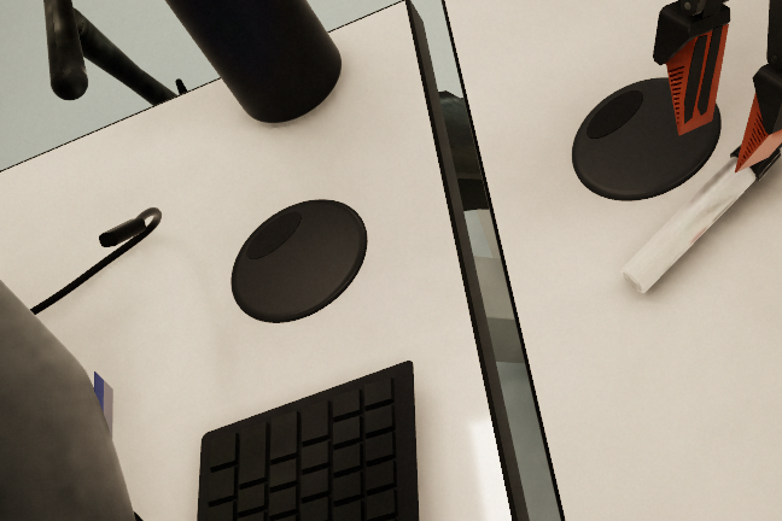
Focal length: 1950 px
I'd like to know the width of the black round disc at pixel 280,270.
0.091 m
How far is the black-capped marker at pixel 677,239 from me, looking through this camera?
1.056 m
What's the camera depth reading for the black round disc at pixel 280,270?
1.170 m
